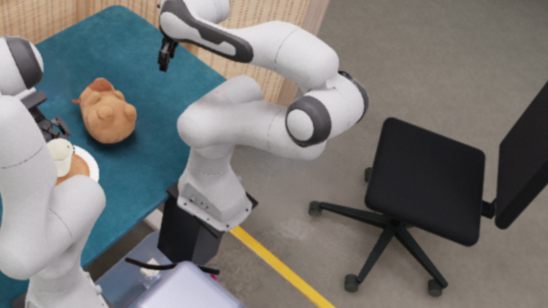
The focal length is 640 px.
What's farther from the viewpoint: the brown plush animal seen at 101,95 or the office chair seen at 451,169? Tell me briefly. Looks like the office chair.
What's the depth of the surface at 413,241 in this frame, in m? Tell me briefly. Somewhere near 2.68 m.
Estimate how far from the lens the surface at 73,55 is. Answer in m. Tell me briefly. Depth: 2.06 m.
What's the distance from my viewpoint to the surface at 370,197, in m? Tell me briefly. Its depth is about 2.31 m.
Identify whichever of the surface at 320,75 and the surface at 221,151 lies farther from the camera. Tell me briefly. The surface at 221,151, it's more distant.
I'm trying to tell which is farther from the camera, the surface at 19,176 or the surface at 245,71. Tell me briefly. That would be the surface at 245,71.
